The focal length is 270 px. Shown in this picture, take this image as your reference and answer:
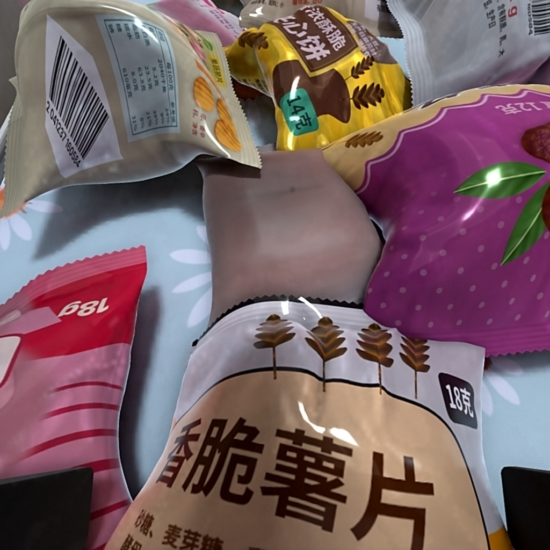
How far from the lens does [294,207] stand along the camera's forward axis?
10.4cm

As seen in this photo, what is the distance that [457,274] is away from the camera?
0.07 metres

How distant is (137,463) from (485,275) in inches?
4.95

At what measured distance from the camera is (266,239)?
9.9 cm

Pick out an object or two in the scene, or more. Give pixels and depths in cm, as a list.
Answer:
- beige snack bag (71, 98): 9.9 cm

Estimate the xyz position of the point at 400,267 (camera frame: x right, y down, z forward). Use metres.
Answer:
(0.036, -0.002, 0.078)

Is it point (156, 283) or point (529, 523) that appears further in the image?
point (156, 283)

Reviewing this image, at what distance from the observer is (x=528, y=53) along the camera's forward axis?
0.11 m

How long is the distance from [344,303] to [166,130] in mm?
97

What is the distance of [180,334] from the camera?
112mm

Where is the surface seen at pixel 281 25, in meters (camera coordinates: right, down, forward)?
(0.003, -0.120, 0.129)

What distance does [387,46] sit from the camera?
0.13m

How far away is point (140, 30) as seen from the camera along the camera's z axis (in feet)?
0.30

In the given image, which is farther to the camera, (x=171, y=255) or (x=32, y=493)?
(x=171, y=255)

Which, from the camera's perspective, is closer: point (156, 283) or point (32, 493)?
point (32, 493)

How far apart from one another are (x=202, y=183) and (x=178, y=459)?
0.13m

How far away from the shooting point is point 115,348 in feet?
0.26
